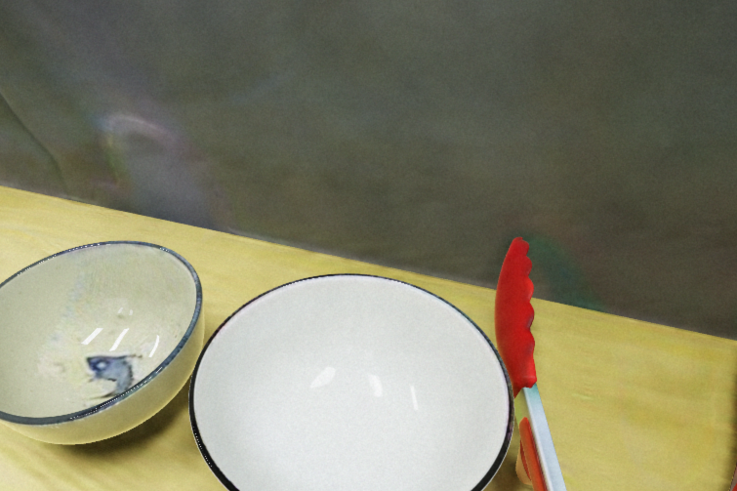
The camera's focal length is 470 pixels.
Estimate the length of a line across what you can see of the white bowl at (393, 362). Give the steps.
Actual size ~ 12.7 cm
Opposite edges: (210, 337), (491, 478)
Size in pixels = sqrt((491 - 210)**2 + (478 - 337)**2) = 314 px
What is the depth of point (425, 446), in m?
0.215
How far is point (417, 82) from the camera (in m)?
0.220
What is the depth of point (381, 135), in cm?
25.8
